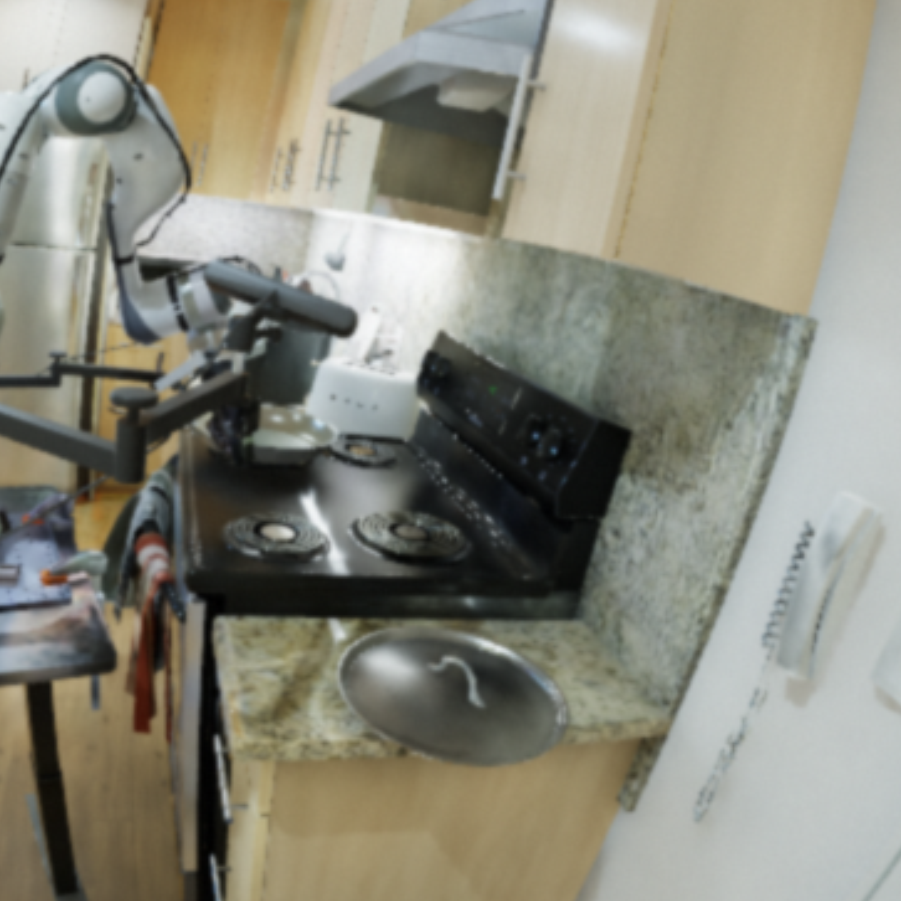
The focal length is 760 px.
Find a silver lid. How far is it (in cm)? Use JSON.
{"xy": [433, 673], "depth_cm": 100.8}
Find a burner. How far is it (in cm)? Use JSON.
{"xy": [274, 532], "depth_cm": 119.7}
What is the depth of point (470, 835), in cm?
108.7
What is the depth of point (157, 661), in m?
1.44
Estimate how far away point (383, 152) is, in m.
1.54
